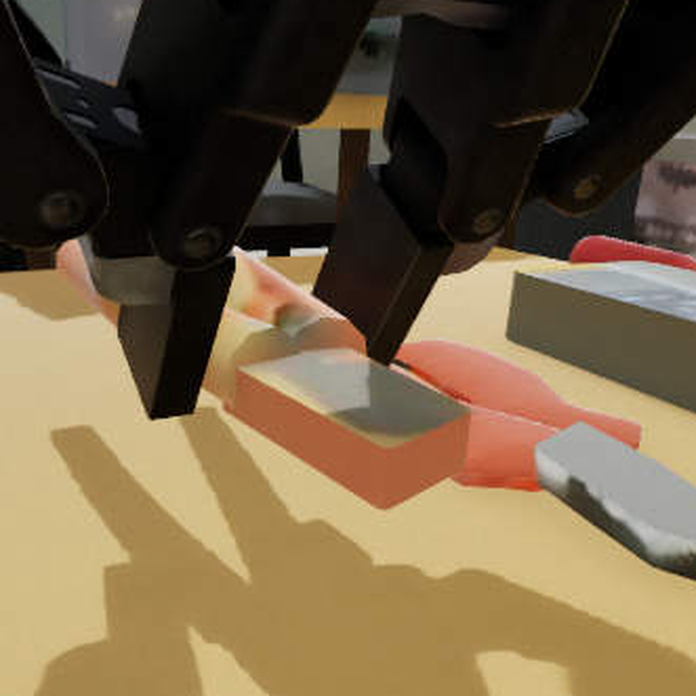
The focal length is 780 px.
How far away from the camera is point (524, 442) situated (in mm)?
197

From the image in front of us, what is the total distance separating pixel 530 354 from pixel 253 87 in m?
0.24

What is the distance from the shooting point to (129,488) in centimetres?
17.9

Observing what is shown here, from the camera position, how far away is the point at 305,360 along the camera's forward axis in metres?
0.13

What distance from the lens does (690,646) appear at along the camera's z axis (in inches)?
5.39

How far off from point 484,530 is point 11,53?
134mm

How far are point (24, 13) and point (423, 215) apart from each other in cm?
6.5

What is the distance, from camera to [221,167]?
94 mm

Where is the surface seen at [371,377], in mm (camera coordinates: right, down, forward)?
(3, 5, 125)

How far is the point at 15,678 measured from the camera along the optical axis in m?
0.12

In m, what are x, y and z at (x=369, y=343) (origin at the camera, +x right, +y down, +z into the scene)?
(0.003, 0.000, 0.144)

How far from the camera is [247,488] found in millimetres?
183

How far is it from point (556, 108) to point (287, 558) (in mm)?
97

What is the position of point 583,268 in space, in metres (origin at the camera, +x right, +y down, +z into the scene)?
(0.095, -0.031, 0.329)

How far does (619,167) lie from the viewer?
5.14 inches

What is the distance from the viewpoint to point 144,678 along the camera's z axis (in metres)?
0.12

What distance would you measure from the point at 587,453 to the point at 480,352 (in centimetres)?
9.5
